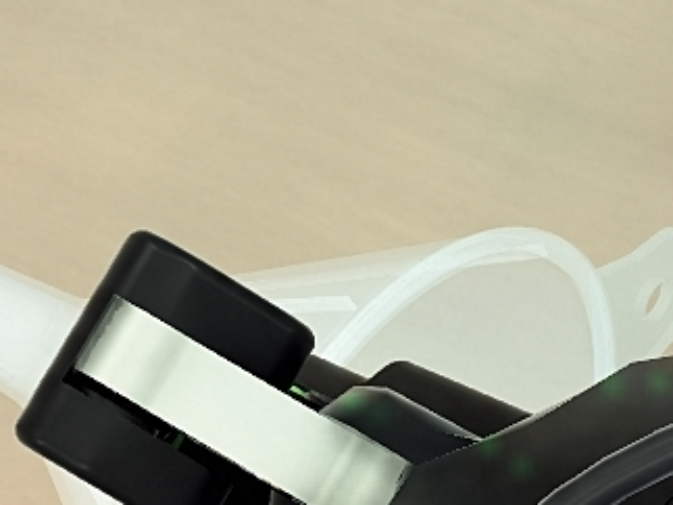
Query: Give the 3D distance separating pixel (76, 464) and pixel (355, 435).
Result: 3.0 cm
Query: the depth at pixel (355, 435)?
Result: 39.4 cm
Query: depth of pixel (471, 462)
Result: 37.7 cm
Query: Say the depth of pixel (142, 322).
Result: 39.7 cm
